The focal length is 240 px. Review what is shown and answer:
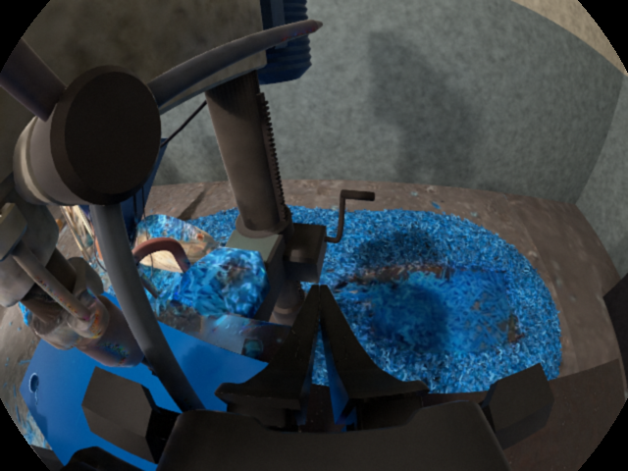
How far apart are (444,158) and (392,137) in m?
0.362

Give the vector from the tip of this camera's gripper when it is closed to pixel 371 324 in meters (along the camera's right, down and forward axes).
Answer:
(0.201, 0.284, 0.674)

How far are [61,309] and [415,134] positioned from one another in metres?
1.495

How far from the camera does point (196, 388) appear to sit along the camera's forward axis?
24.0 centimetres

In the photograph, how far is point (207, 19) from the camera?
170 millimetres

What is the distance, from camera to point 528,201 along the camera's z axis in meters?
1.290

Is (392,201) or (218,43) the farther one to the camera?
(392,201)

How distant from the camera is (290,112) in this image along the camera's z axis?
48.39 inches

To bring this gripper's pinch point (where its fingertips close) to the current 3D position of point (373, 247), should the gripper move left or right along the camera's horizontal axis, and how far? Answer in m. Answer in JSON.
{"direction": "right", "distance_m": 0.259}

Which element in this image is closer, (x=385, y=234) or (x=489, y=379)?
(x=489, y=379)

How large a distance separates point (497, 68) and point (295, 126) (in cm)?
121.3

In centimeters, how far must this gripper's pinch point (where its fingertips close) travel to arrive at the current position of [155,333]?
8.8

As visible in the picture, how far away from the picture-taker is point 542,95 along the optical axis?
82.1 centimetres

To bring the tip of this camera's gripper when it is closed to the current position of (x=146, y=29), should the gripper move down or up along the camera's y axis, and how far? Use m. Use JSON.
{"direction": "up", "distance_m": 0.194}

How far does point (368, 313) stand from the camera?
2.746 feet

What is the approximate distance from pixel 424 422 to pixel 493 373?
0.996m

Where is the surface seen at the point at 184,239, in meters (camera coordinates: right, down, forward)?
(-0.580, 0.020, 0.991)

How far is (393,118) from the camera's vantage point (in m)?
1.178

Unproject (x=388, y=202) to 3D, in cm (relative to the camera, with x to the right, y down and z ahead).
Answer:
(42.1, -18.7, 133.3)

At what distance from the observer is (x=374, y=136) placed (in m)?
1.278

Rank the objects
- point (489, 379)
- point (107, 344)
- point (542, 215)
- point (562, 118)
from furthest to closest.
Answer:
point (542, 215) → point (562, 118) → point (489, 379) → point (107, 344)

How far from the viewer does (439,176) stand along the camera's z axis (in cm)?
138.8

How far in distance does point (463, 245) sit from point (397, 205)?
43.2cm

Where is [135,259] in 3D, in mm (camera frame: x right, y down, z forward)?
(-282, 38, 313)

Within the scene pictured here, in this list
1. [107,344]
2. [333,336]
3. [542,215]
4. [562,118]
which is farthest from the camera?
[542,215]

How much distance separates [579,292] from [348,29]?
1869 mm
